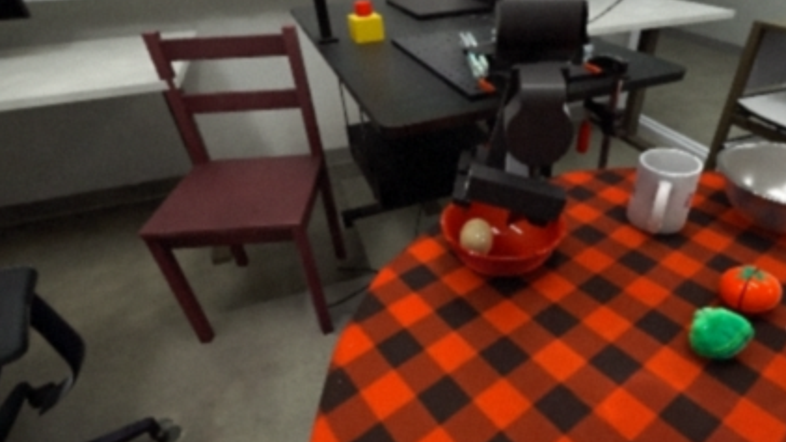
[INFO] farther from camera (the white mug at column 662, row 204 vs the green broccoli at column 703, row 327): The white mug
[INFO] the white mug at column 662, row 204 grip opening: 3.2 inches
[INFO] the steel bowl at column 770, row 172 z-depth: 28.0 inches
